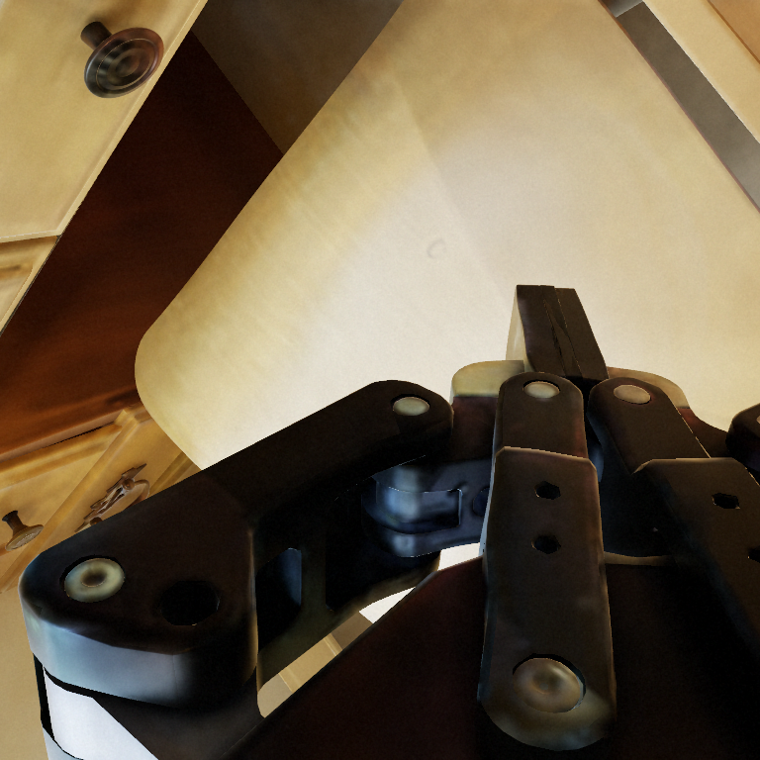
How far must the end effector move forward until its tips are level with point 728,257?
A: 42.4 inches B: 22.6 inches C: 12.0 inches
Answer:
C
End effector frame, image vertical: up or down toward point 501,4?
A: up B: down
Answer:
A
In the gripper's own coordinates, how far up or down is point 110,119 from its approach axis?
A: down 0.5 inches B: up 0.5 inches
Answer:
A
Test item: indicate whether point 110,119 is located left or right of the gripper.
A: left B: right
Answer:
A
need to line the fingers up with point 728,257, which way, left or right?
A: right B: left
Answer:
A
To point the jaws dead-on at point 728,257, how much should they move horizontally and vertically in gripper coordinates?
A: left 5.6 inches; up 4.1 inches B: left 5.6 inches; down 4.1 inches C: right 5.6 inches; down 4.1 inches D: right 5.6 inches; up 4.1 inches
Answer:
C
